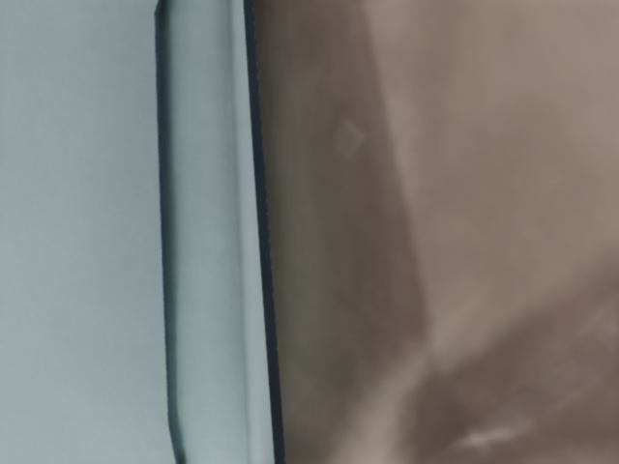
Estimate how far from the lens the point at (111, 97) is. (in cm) Around 9.3 centimeters.
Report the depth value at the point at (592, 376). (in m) Around 0.077 meters.
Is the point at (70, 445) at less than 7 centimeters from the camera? Nope.
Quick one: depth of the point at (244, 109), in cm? Around 7.6 centimeters.
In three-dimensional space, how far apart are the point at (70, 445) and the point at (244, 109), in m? Around 0.116 meters.
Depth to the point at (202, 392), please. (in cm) Around 11.5 centimeters.
